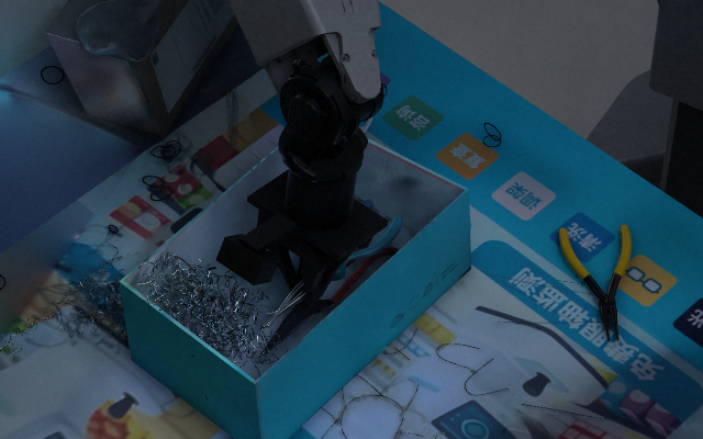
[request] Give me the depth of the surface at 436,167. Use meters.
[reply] 1.80 m
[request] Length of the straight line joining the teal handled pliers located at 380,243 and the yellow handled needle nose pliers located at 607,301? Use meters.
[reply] 0.21 m
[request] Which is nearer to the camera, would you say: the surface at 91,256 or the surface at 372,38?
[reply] the surface at 372,38
